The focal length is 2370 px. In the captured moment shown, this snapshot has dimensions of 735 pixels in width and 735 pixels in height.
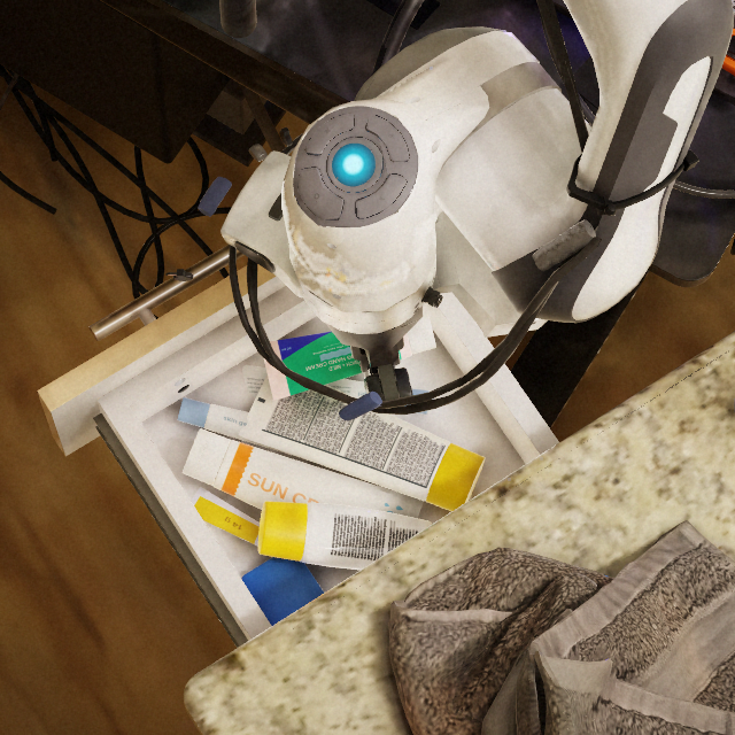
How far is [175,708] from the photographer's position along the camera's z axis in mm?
2288

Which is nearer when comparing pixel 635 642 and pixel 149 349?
pixel 635 642

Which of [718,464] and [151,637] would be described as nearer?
[718,464]

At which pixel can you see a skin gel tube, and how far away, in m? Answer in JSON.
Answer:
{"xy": [219, 422], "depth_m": 1.623}

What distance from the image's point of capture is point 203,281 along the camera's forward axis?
95.08 inches

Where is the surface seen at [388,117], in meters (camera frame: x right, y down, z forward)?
(0.012, -0.136, 1.288)

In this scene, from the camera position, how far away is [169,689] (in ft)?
7.52

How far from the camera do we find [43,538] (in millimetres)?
2332

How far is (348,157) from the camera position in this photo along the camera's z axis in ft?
4.21

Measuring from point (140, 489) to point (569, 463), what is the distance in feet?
0.96

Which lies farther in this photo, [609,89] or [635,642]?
[635,642]

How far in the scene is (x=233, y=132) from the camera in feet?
7.88

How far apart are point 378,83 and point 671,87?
0.21 m

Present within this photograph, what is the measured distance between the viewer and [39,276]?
2.41m

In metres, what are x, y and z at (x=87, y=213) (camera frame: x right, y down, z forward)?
(-0.286, -0.158, 2.432)

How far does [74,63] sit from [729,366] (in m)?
0.87

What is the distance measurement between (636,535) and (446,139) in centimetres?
32.8

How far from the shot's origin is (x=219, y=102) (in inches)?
92.70
